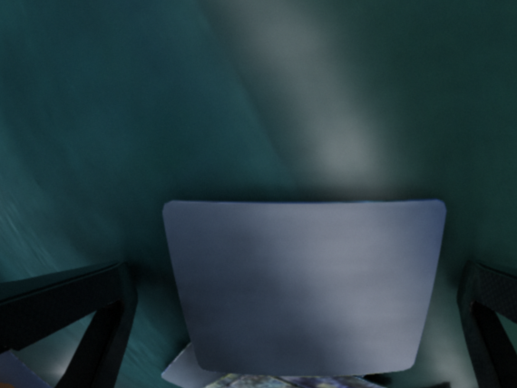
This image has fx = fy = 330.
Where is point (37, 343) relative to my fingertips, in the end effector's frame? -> 0.132 m to the left, 0.062 m down, 0.013 m forward.
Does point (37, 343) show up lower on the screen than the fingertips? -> Yes.
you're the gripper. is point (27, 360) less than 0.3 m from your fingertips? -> Yes.
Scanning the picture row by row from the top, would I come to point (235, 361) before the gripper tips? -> No.
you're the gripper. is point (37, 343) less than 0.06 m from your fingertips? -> No.
